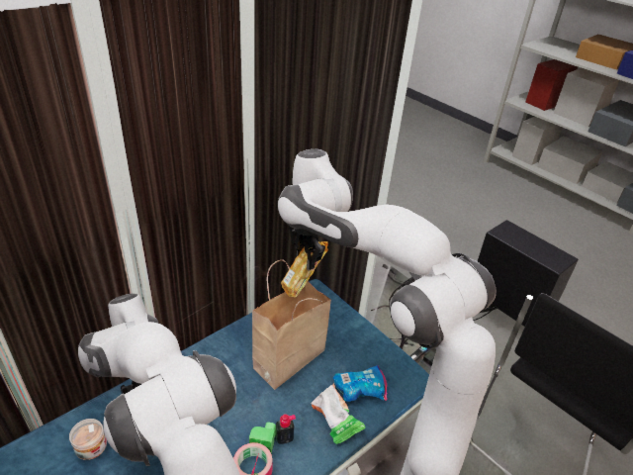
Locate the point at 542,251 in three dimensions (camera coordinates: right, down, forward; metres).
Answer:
(1.168, 0.074, 2.738)

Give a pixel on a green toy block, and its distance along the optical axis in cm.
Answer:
(255, 433), 142.9 cm

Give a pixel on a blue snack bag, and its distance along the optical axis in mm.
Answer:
[366, 381], 1602 mm

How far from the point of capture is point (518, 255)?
8.999ft

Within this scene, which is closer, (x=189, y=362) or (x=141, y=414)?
(x=141, y=414)

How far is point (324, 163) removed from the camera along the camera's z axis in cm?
125.0

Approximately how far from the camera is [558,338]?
5.844 feet

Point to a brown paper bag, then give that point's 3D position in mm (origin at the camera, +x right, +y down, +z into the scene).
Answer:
(279, 342), at (-106, 301, 1512)

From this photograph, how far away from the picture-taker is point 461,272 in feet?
3.240

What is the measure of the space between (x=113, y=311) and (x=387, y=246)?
0.684 meters

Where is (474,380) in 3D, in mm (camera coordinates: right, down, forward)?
(287, 260, 963)

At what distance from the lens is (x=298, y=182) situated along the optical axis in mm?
1287

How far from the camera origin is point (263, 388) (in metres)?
1.618

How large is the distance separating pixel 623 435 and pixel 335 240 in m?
1.425

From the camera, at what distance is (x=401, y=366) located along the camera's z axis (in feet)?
5.629

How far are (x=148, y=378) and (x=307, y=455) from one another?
27.74 inches

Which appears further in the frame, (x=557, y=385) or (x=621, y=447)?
(x=557, y=385)

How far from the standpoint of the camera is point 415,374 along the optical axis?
66.70 inches

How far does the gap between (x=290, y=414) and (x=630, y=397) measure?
106.8cm

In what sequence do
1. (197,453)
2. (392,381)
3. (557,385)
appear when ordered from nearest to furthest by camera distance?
1. (197,453)
2. (392,381)
3. (557,385)
